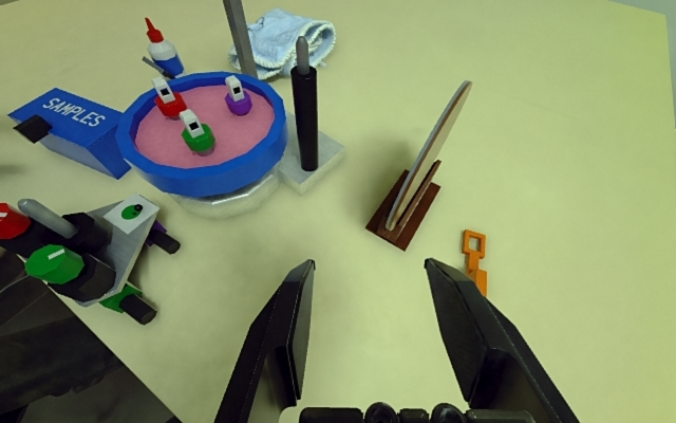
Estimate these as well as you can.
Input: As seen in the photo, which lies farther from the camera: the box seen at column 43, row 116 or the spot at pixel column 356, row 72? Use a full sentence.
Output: Between the box seen at column 43, row 116 and the spot at pixel column 356, row 72, the object deeper in the scene is the spot at pixel column 356, row 72.
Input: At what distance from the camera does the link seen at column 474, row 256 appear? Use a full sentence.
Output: From the lens, the link seen at column 474, row 256 is about 28.0 cm away.
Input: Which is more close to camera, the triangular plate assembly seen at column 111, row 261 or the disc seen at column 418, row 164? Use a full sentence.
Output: Of the triangular plate assembly seen at column 111, row 261 and the disc seen at column 418, row 164, the shallower in depth is the disc.
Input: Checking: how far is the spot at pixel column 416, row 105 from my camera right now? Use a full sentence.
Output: The spot at pixel column 416, row 105 appears at a camera distance of 42.5 cm.
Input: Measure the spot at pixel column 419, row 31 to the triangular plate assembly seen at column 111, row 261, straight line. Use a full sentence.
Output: The direct distance between the spot at pixel column 419, row 31 and the triangular plate assembly seen at column 111, row 261 works out to 65.3 cm.
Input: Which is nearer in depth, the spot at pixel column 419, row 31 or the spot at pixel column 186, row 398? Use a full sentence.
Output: Comparing the spot at pixel column 419, row 31 with the spot at pixel column 186, row 398, the nearer to the camera is the spot at pixel column 186, row 398.
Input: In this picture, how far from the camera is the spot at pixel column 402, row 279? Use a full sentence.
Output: The camera's distance to the spot at pixel column 402, row 279 comes out to 27.0 cm.
